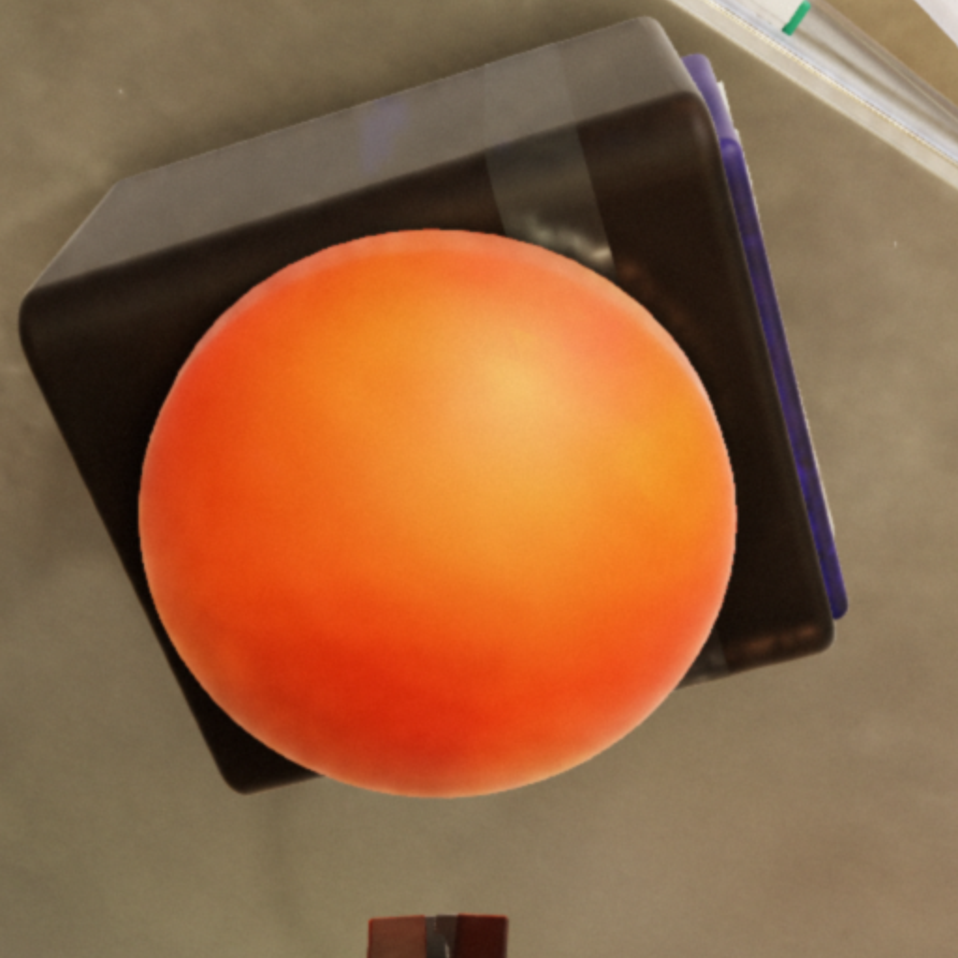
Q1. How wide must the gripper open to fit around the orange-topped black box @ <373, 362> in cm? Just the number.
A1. 10.7

